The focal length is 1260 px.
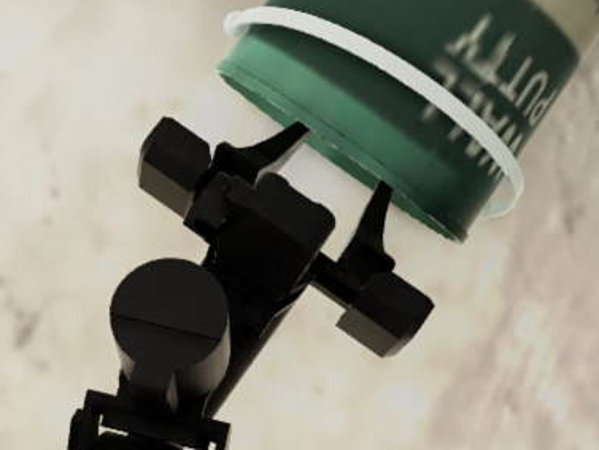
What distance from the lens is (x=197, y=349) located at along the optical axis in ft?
1.944

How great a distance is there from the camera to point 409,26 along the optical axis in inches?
25.68

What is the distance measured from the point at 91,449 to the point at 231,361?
3.47 inches

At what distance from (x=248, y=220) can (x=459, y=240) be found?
0.435ft

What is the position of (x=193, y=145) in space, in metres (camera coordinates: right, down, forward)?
(-0.060, -0.044, 0.703)

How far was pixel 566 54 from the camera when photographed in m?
0.690

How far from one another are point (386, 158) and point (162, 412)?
174mm

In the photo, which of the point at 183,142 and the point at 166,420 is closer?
the point at 166,420

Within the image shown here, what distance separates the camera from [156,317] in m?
0.596

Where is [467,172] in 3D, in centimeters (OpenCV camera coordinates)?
(9.0, -2.8, 67.8)

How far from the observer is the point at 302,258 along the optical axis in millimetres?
643

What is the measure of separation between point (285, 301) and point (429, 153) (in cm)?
11.1

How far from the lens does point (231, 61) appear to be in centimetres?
70.1

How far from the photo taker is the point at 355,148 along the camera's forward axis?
0.649 meters

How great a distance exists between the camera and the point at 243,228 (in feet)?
2.132

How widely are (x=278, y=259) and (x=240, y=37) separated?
139mm

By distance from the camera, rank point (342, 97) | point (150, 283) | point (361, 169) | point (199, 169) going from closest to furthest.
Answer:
1. point (150, 283)
2. point (342, 97)
3. point (199, 169)
4. point (361, 169)

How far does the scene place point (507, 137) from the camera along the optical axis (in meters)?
0.688

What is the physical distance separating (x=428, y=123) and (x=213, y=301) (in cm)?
15.1

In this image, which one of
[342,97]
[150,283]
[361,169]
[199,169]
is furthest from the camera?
[361,169]

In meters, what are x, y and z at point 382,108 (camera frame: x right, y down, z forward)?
(0.043, -0.060, 0.651)

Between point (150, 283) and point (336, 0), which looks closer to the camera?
point (150, 283)

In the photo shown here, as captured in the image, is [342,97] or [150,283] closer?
[150,283]
